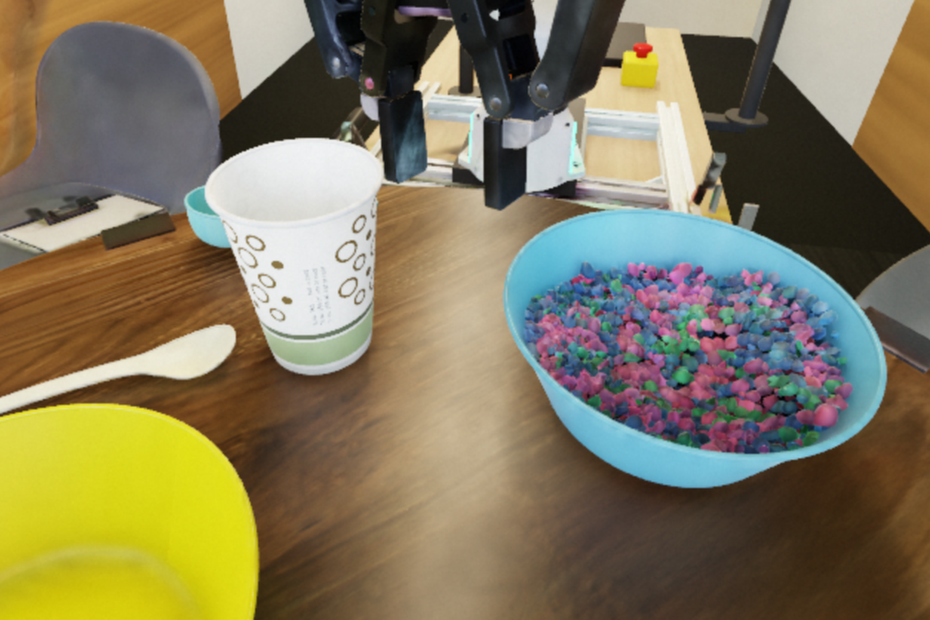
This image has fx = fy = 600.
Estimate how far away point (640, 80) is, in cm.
127.2
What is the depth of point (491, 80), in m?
0.209
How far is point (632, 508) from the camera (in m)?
0.280
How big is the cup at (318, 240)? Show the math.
True span ≈ 12.9 cm
Endpoints: (276, 142), (366, 349)
Span in the image = √((366 - 276)² + (349 - 142)²) = 226 px
